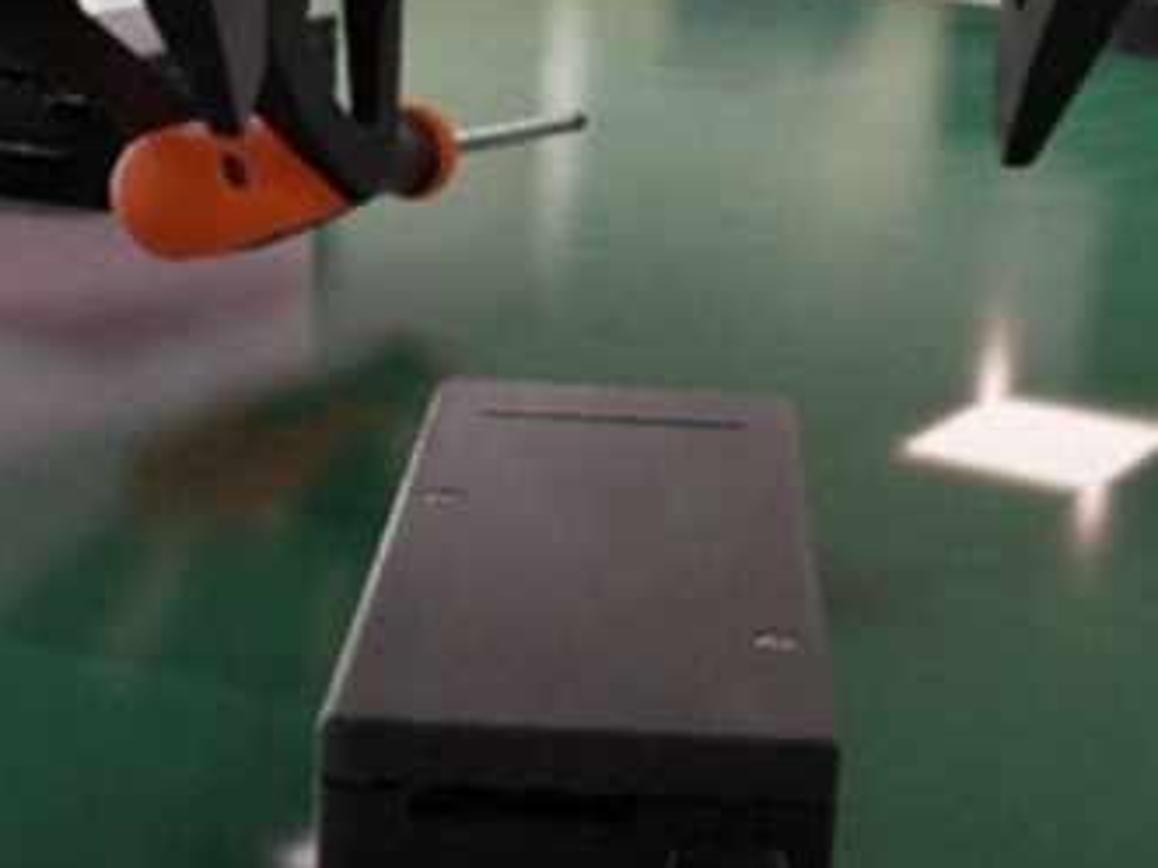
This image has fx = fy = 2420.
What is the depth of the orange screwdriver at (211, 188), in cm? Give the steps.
True size ≈ 3.6 cm
Edges: (115, 213), (307, 165)
Size in the image = √((307 - 115)² + (213 - 165)²) = 198 px
Distance from the camera = focal length × true size / size in the image = 2420 × 3.6 / 198 = 44.0 cm
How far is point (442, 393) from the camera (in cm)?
28.5
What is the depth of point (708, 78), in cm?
76.2
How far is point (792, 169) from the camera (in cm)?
62.2
